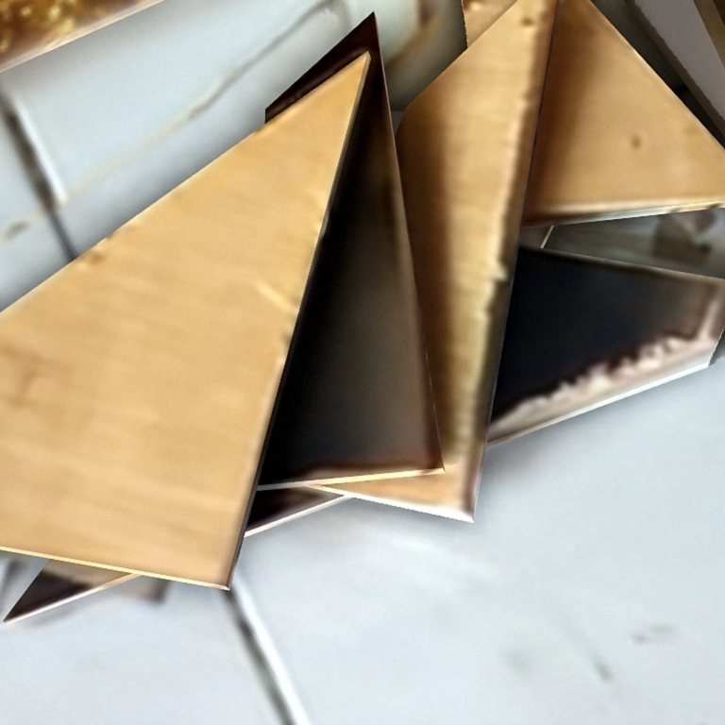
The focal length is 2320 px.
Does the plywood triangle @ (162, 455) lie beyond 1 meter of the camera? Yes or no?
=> no
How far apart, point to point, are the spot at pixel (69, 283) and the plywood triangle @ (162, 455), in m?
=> 0.048
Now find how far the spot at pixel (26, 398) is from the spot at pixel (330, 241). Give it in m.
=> 0.077
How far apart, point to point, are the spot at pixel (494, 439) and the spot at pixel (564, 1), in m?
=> 0.108
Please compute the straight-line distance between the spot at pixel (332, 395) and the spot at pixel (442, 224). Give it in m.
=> 0.048
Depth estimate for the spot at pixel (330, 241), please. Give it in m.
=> 0.526
